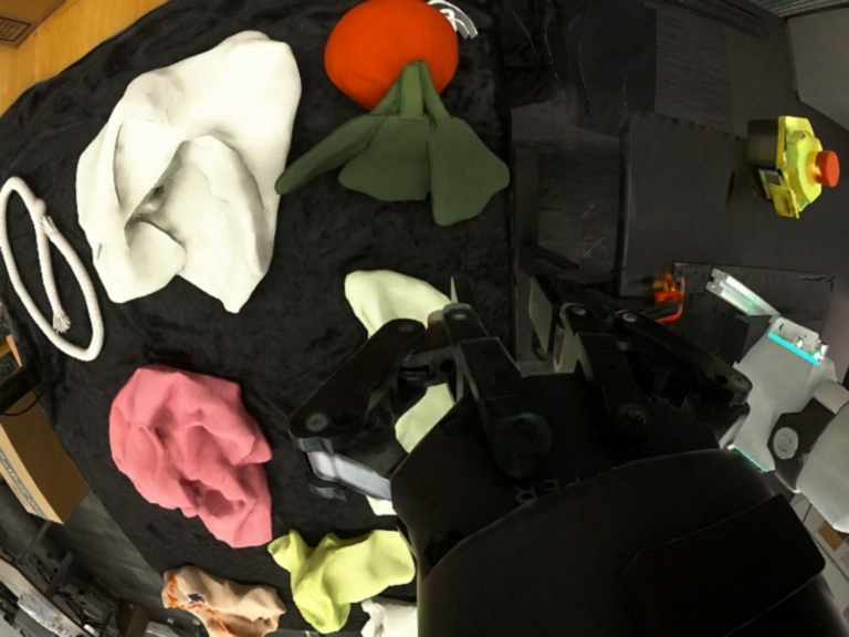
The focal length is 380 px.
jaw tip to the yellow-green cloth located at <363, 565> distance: 0.363 m.
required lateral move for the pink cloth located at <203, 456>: Left.
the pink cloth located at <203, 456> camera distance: 0.291 m.
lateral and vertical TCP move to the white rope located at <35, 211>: Left: 0.412 m, up: 0.063 m.
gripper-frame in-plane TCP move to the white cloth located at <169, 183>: Left: 0.226 m, up: 0.057 m.
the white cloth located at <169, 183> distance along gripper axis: 0.096 m.
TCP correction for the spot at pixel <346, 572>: Left: 0.120 m, down: 0.343 m.
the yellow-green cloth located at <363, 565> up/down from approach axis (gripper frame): Down: 0.346 m.
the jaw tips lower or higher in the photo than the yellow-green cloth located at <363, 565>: Higher.
